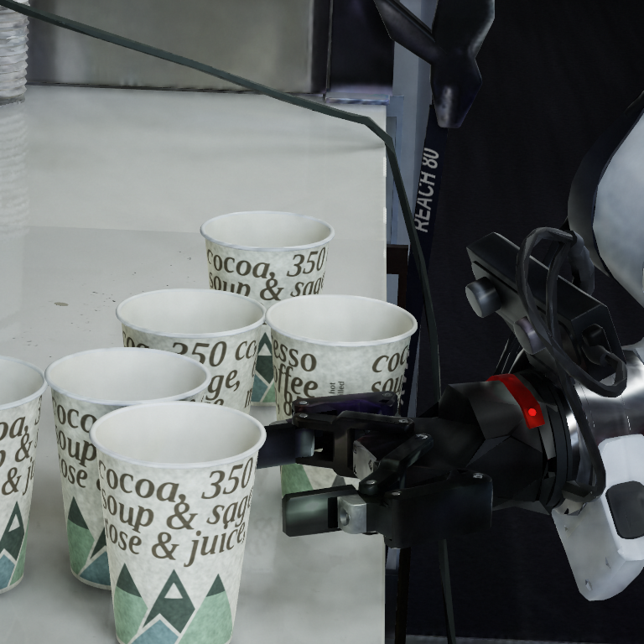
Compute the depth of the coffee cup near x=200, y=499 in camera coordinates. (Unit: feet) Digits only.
3.7
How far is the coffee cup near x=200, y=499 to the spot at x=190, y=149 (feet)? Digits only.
3.5
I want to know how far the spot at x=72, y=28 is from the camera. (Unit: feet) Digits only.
6.7
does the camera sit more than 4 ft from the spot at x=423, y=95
Yes
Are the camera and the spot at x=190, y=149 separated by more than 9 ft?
No
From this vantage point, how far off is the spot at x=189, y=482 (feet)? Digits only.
3.7
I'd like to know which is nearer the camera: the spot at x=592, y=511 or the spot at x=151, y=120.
spot at x=592, y=511
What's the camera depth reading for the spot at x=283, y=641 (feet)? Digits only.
3.9
